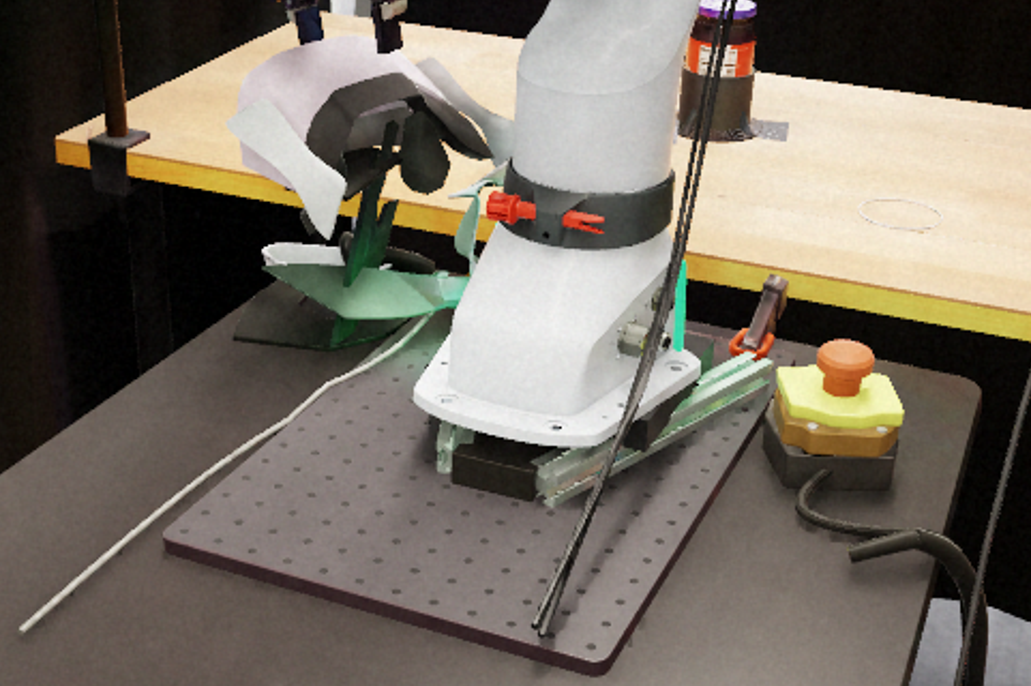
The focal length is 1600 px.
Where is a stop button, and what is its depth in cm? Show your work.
Position in the image: (847, 408)
Opposite edges: (829, 490), (837, 341)
Span in pixels = sqrt((837 - 829)^2 + (490 - 341)^2) = 149 px
Actual span ≈ 10.5 cm
Distance from the camera = focal length * actual span / span in pixels = 1600 * 10.5 / 149 = 112.8 cm
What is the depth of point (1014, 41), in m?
2.087
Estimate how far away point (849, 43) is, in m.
2.205
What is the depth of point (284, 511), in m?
1.055
